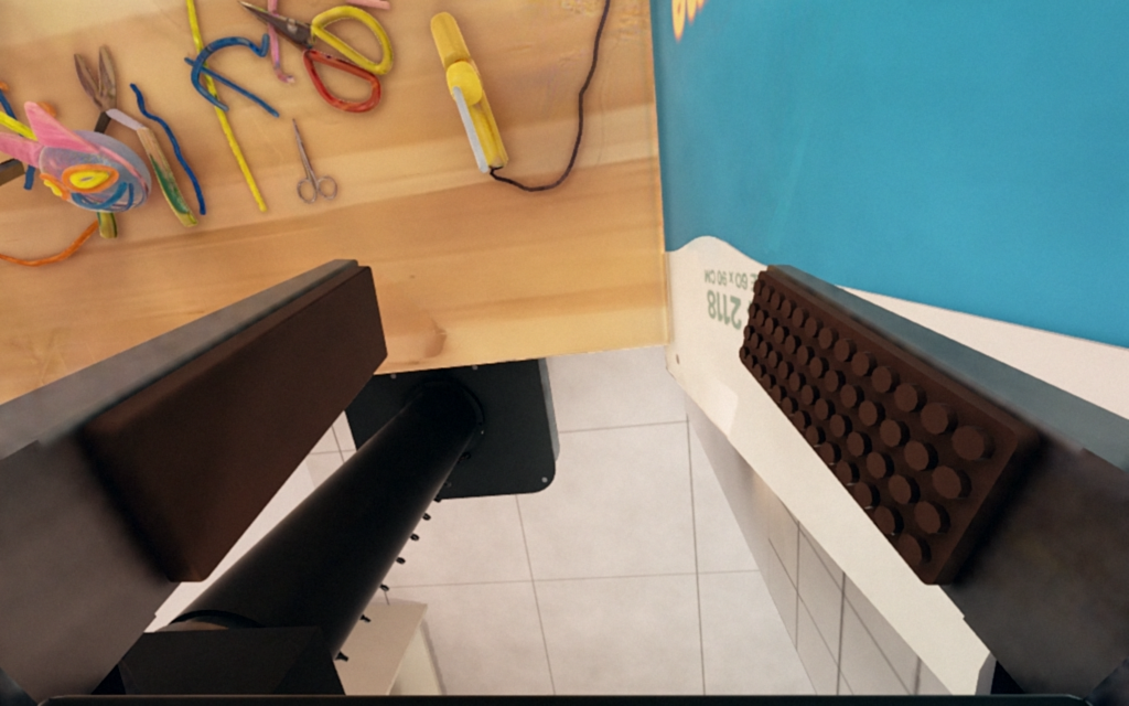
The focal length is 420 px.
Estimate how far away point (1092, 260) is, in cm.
11.6
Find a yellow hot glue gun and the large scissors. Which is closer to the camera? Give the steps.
Yellow hot glue gun: pixel (455, 63), depth ≈ 37.4 cm
Large scissors: pixel (299, 35), depth ≈ 44.6 cm
Compare the depths: 37.4 < 44.6
Answer: yellow hot glue gun
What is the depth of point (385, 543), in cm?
56.9
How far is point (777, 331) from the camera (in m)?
0.07
